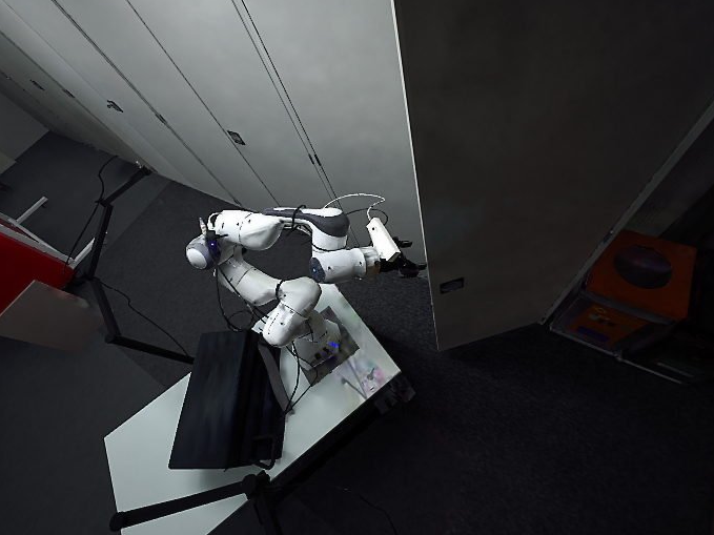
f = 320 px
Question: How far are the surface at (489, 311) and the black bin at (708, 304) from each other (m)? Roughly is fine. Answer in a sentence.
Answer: I'd say 0.8 m.

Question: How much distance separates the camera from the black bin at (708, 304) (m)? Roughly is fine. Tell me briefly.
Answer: 1.2 m or so.

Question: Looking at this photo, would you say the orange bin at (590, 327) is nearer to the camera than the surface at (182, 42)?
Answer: Nope.

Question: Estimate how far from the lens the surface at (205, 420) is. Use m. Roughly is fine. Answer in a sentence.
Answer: The camera is 1.2 m from the surface at (205, 420).

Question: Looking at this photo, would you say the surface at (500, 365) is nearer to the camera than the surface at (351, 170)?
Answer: Nope.

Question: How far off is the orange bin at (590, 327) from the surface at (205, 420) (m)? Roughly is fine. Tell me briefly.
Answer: Best guess: 1.8 m.

